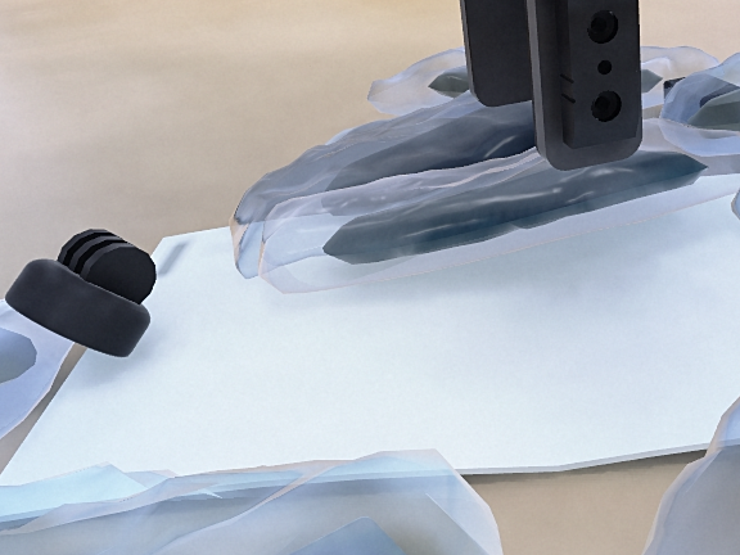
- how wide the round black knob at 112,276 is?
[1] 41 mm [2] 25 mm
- 2
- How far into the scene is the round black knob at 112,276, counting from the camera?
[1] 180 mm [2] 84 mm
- 1
